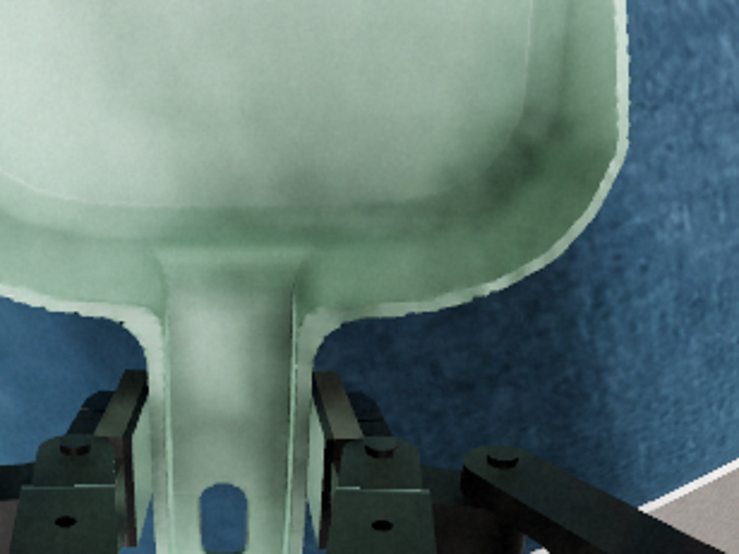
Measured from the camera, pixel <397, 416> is 8.8 in away.
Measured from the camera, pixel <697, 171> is 8.0 in away.
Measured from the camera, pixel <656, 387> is 9.4 in away.
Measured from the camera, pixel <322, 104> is 5.5 in away.
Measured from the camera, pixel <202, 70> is 5.2 in away.
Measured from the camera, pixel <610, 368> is 9.1 in away.
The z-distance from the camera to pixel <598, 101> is 5.2 in.
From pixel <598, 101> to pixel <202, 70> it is 3.0 in.
